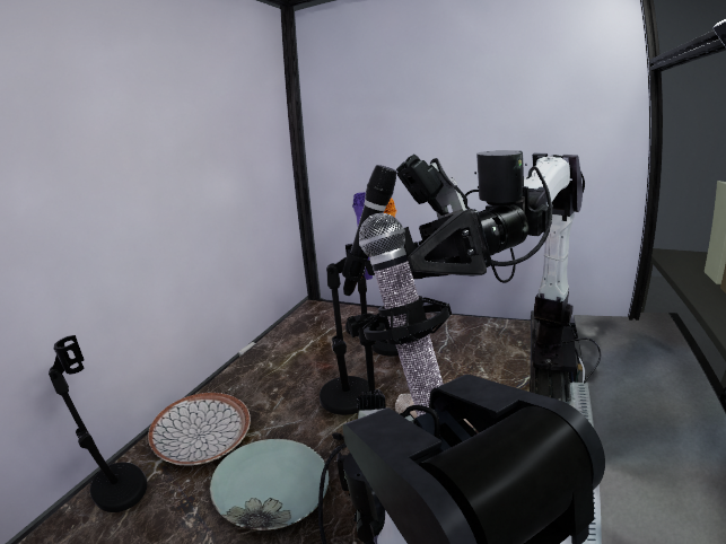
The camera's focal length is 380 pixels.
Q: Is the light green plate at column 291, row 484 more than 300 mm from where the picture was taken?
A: yes
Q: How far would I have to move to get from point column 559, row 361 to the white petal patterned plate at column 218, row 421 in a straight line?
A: 748 mm
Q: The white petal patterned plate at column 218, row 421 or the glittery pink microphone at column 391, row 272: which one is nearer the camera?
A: the glittery pink microphone
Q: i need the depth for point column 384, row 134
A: 1044 mm
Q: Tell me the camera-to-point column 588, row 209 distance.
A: 887 mm
